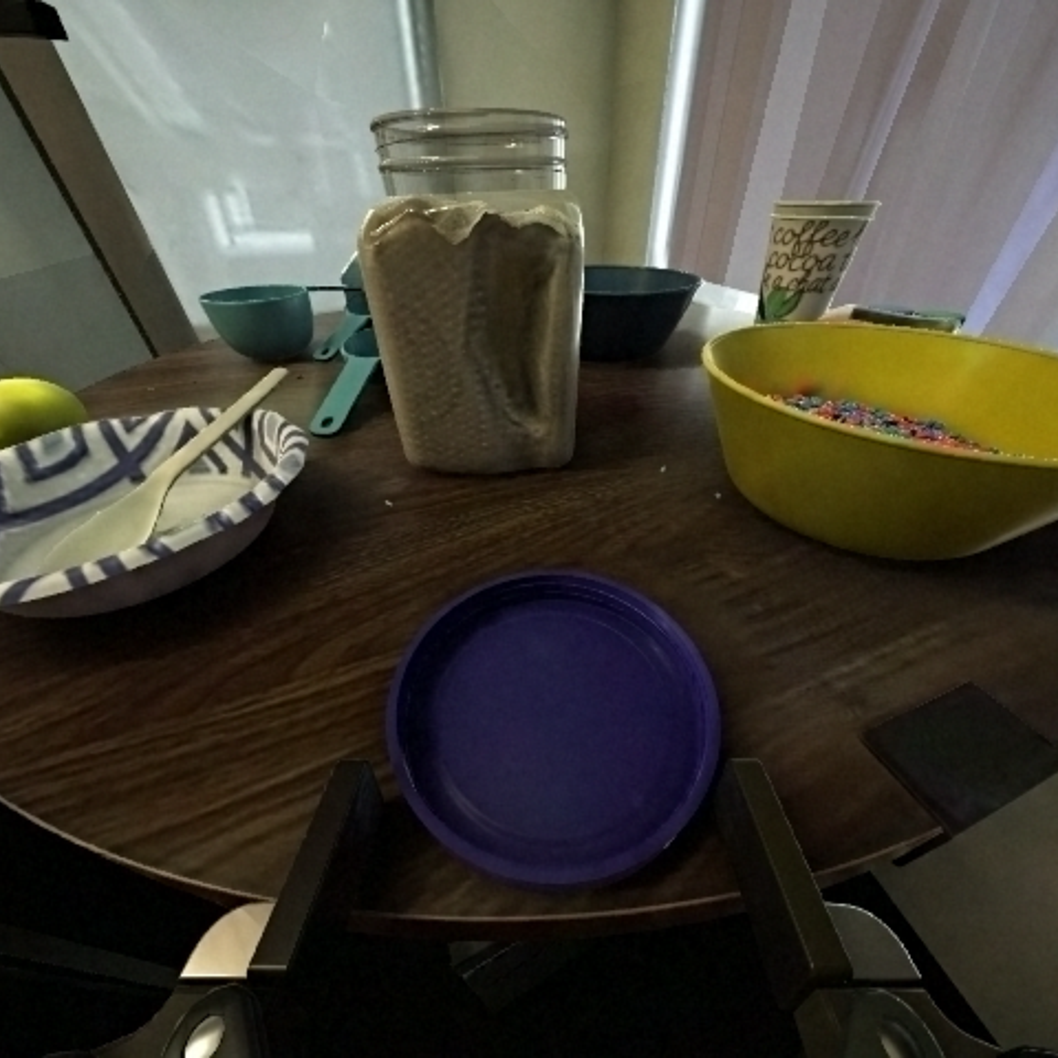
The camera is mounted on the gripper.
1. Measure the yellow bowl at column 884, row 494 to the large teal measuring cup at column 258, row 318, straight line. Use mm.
474 millimetres
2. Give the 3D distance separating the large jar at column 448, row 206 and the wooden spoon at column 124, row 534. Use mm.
201 millimetres
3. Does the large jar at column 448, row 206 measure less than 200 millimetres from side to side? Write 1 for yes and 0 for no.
1
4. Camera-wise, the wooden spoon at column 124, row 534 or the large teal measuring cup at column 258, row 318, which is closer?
the wooden spoon
